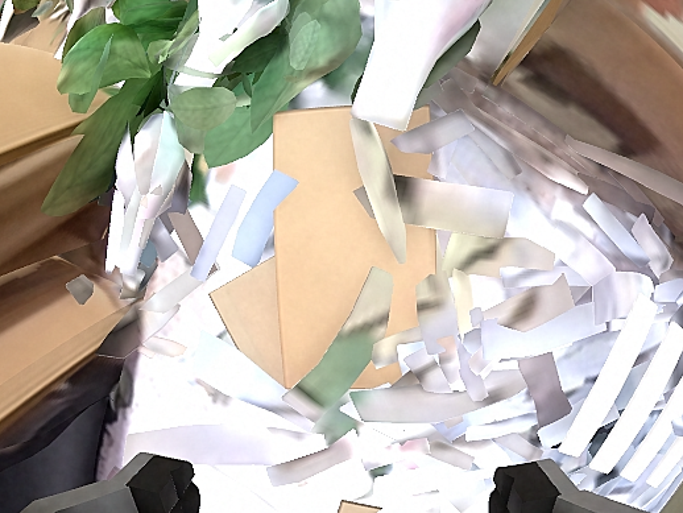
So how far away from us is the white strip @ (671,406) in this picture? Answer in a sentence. From the viewpoint of this photo, the white strip @ (671,406) is 11.3cm away.
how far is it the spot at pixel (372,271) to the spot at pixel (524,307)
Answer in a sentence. The segment joining the spot at pixel (372,271) and the spot at pixel (524,307) has a length of 7.1cm.
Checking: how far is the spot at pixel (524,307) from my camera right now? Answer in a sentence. The camera sees the spot at pixel (524,307) at a depth of 14.4cm.
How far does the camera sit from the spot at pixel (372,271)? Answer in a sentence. Looking through the camera, the spot at pixel (372,271) is about 14.9cm away.
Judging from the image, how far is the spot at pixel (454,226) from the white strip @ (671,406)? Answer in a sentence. As the crow flies, the spot at pixel (454,226) to the white strip @ (671,406) is 15.4cm.
